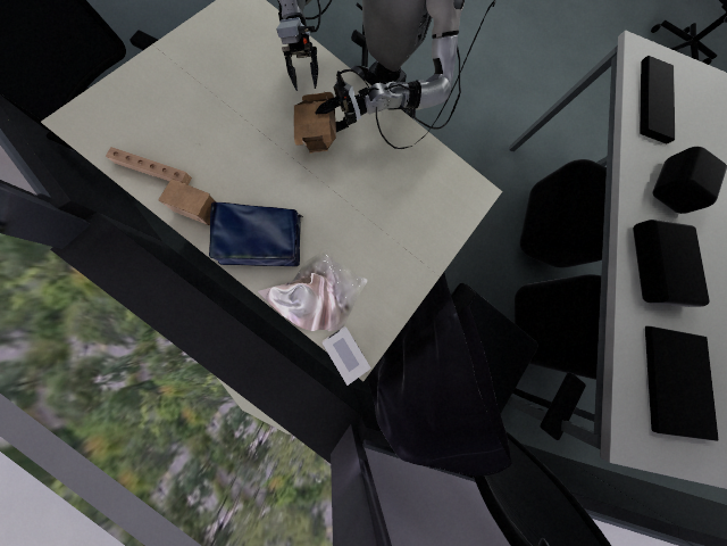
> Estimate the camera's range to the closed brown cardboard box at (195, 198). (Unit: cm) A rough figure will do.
About 63 cm
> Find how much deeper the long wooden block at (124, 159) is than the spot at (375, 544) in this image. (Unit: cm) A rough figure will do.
About 19 cm
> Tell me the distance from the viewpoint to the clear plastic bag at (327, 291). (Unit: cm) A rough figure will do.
About 69 cm
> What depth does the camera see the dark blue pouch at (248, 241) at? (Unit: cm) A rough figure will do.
About 65 cm
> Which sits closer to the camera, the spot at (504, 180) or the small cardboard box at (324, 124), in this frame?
The small cardboard box at (324, 124)
